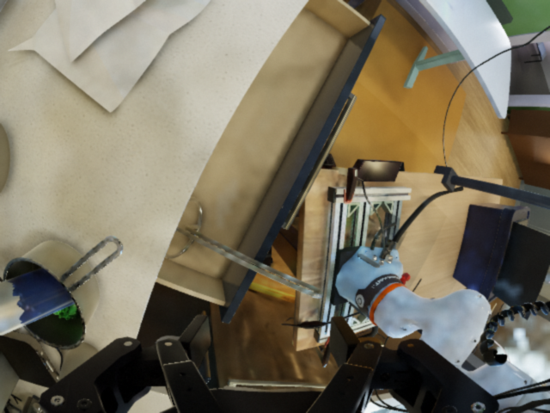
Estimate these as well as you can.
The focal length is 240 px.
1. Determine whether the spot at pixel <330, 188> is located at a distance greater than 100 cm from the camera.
No
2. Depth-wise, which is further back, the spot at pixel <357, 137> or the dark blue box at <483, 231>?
The spot at pixel <357, 137>
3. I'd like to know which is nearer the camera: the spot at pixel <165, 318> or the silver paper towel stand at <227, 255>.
The silver paper towel stand at <227, 255>
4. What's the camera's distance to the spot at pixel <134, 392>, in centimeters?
7.1 cm
